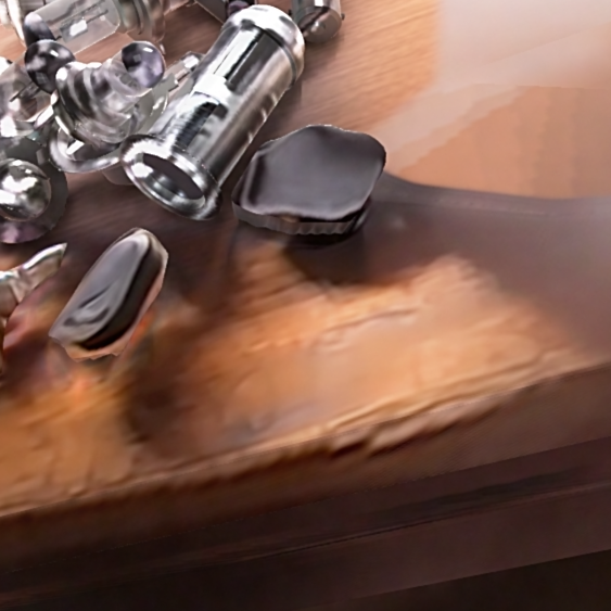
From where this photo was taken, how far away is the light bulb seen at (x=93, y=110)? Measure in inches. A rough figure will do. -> 9 in.
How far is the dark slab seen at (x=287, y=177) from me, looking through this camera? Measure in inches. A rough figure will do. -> 8 in.
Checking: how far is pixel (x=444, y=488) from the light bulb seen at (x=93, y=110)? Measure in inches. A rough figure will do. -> 6 in.
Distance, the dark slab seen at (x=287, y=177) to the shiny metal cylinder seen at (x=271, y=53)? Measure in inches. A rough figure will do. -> 2 in.
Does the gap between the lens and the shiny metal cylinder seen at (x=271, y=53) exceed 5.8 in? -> Yes.
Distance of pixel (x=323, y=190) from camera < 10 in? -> Yes.
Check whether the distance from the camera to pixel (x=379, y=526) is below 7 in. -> No.
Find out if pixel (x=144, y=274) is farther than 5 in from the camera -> Yes.
